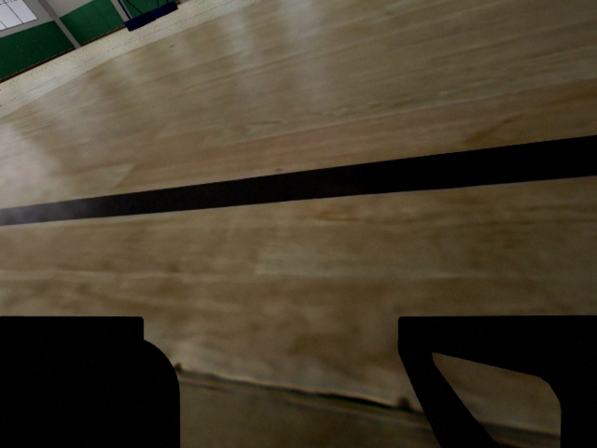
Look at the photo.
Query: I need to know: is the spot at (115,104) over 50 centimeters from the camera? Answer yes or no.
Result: yes
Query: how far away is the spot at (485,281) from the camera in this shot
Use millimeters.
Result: ~129 millimeters
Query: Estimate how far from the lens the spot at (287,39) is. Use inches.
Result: ~24 inches
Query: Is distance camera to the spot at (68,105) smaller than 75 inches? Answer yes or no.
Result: yes
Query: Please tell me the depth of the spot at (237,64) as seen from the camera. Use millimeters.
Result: ~595 millimeters
